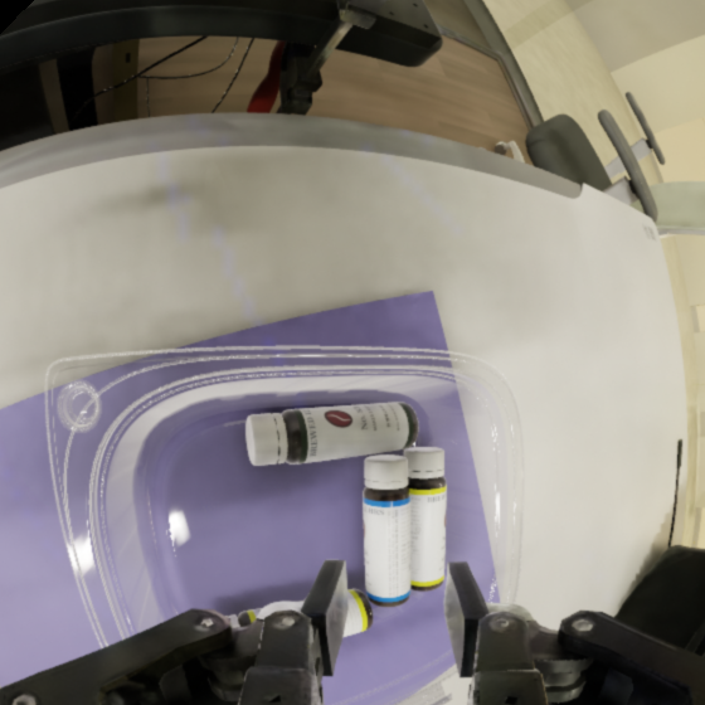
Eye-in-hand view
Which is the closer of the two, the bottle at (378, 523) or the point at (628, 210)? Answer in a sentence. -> In the depth comparison of the bottle at (378, 523) and the point at (628, 210), the closer one is the bottle at (378, 523).
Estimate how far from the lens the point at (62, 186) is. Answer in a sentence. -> In this image, the depth of the point at (62, 186) is roughly 13.0 cm.
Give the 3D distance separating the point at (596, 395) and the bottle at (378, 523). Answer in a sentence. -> The point at (596, 395) and the bottle at (378, 523) sit about 27.2 cm from each other.
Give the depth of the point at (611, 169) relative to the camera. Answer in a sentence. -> In this image, the depth of the point at (611, 169) is roughly 113.0 cm.
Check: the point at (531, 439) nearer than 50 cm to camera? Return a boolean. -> true
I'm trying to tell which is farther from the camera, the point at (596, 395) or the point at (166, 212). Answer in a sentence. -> Ranking the point at (596, 395) and the point at (166, 212) by depth, the farther comes out as the point at (596, 395).
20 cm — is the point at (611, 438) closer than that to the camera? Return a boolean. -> false
